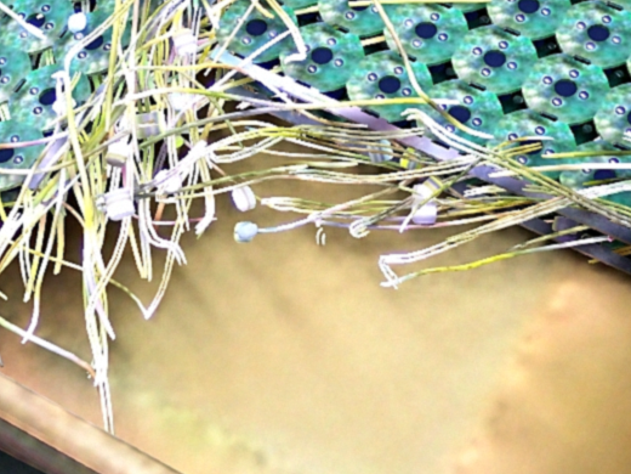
point (x=604, y=399) distance to camera ... 323 mm.
Euclidean distance point (x=533, y=302) to point (x=259, y=63) ... 89 mm.
point-to-point distance point (x=416, y=359)–the circuit board panel located at (x=90, y=51) ... 108 mm.
lens-to-circuit board panel located at (x=90, y=51) distance ... 353 mm.
point (x=597, y=417) to point (x=166, y=209) straight line ... 116 mm.
